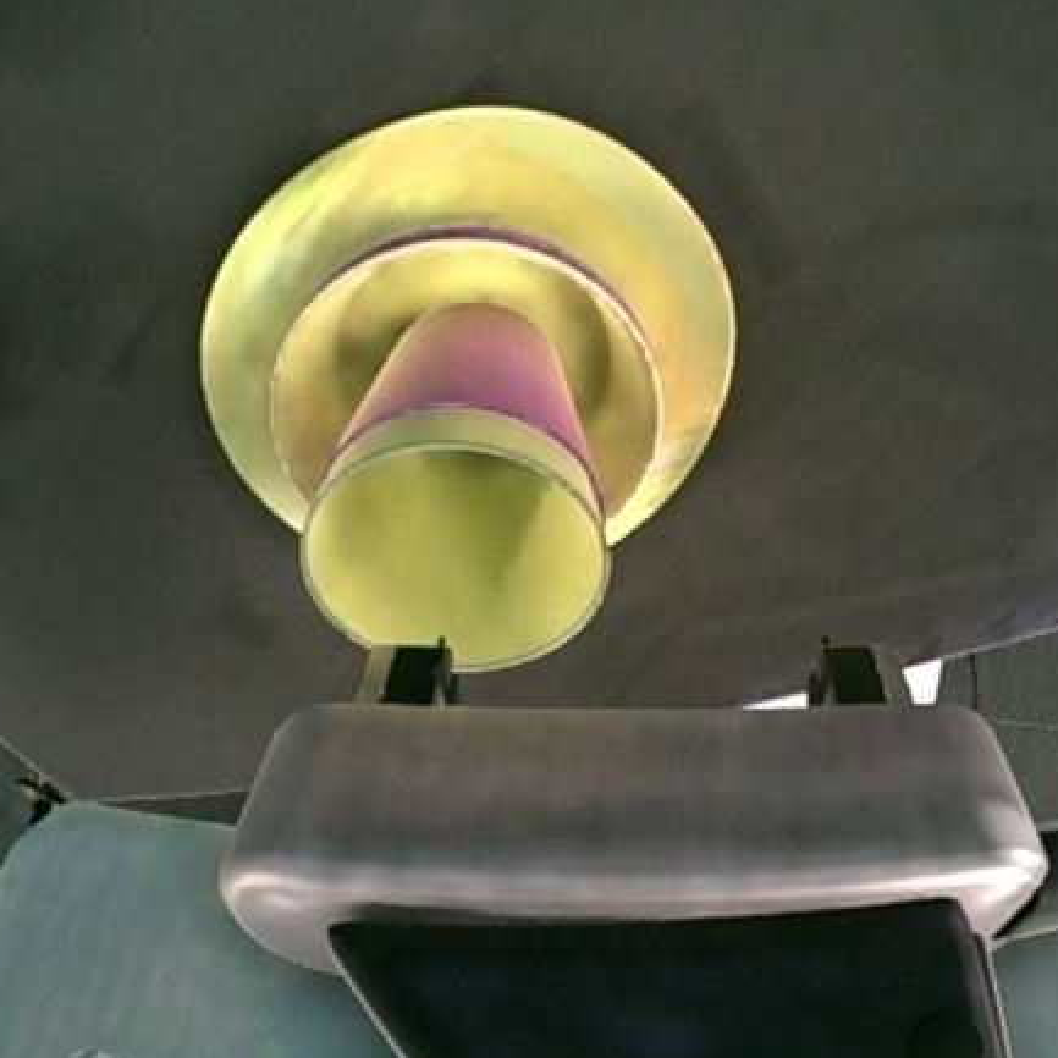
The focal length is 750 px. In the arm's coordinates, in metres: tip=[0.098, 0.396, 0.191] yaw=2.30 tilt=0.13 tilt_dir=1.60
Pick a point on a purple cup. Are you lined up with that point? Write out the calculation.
Purple cup: pixel (485, 372)
Going straight down, the gripper lands at: (586, 326)
Offset right in the image: about -0.029 m
Offset up in the image: about 0.022 m (measured parallel to the ground, though from here the point appears below the landing spot)
Image right, in the arm's axes = (cos(yaw), sin(yaw)) = (cos(2.30), sin(2.30)) = (-0.666, 0.746)
Image up, in the arm's axes = (-sin(yaw), cos(yaw)) = (-0.746, -0.666)
Move = offset right * image right + offset up * image up = -0.029 * (-0.666, 0.746) + 0.022 * (-0.746, -0.666) = (0.003, -0.036) m
Target = tip + move = (0.098, 0.396) + (0.003, -0.036) = (0.101, 0.360) m
Length of the move = sqrt(0.003^2 + (-0.036)^2) = 0.036 m
Lined up (within 0.02 m)? 0.036 >= 0.02, so no
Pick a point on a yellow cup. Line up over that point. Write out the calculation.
Yellow cup: pixel (502, 507)
Going straight down, the gripper lands at: (586, 326)
Offset right in the image: about -0.032 m
Offset up in the image: about -0.041 m
Image right, in the arm's axes = (cos(yaw), sin(yaw)) = (cos(2.30), sin(2.30)) = (-0.666, 0.746)
Image up, in the arm's axes = (-sin(yaw), cos(yaw)) = (-0.746, -0.666)
Move = offset right * image right + offset up * image up = -0.032 * (-0.666, 0.746) + (-0.041) * (-0.746, -0.666) = (0.052, 0.003) m
Target = tip + move = (0.098, 0.396) + (0.052, 0.003) = (0.150, 0.399) m
Length of the move = sqrt(0.052^2 + 0.003^2) = 0.052 m
Lined up before the move (within 0.02 m)? 0.052 >= 0.02, so no
